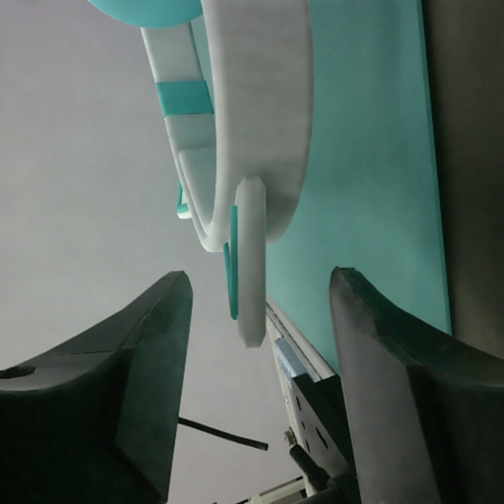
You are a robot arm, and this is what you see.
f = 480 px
Is the gripper going to be short of the surface at column 481, row 84 even after moving 40 mm in the direction it points? (yes/no)
Answer:
No.
Does reaching the surface at column 354, row 168 mean moving the hand left or right? Reply in plain English.
Answer:
Right, that's it.
Tell me the distance from the viewpoint to the surface at column 176, row 184. I need it in millimetres. Reply in plain English.
Answer:
Somewhere near 461 mm.
depth of the surface at column 354, row 168
I need it in millimetres. Reply in plain English.
Answer:
About 187 mm from the camera.
